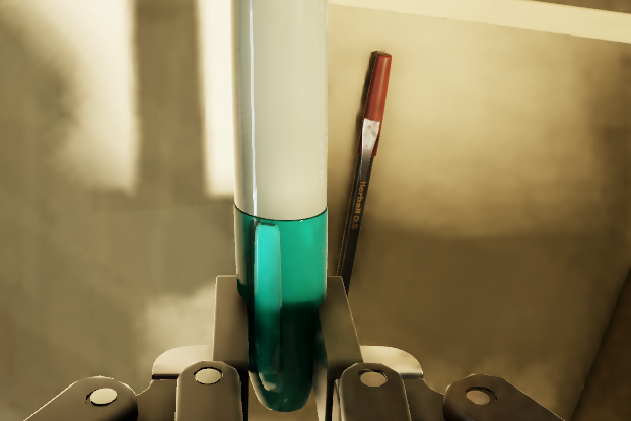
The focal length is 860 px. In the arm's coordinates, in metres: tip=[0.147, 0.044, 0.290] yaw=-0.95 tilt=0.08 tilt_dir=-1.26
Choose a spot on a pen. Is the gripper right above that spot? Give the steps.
Pen: pixel (375, 93)
Where the gripper would land: (219, 31)
Error right in the picture ≈ 0.081 m
Error up in the picture ≈ -0.032 m
Picture right, in the arm's axes = (cos(yaw), sin(yaw)) = (cos(-0.95), sin(-0.95)) = (0.582, -0.813)
Picture up, in the arm's axes = (-sin(yaw), cos(yaw)) = (0.813, 0.582)
Move = error right * picture right + error up * picture up = 0.081 * (0.582, -0.813) + (-0.032) * (0.813, 0.582) = (0.021, -0.084) m
Goal = tip + move = (0.147, 0.044) + (0.021, -0.084) = (0.168, -0.040) m
Length of the move = sqrt(0.021^2 + (-0.084)^2) = 0.087 m
Lined up (within 0.02 m)? 0.087 >= 0.02, so no
